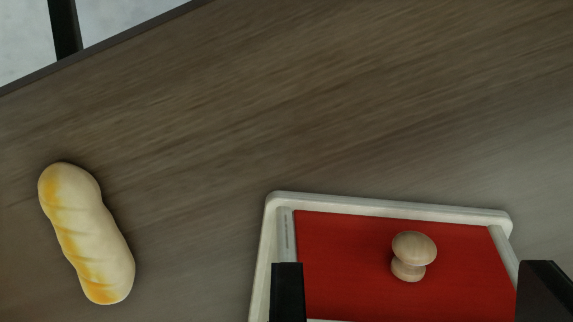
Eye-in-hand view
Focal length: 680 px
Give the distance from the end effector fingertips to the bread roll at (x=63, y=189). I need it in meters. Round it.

0.24

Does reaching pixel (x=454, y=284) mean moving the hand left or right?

right

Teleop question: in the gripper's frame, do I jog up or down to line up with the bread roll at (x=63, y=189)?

down

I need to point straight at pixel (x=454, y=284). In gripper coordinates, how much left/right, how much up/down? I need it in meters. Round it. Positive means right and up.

[0.06, -0.08]

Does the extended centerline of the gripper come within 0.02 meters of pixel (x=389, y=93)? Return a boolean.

False

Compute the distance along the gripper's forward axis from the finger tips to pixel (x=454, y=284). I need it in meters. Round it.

0.17

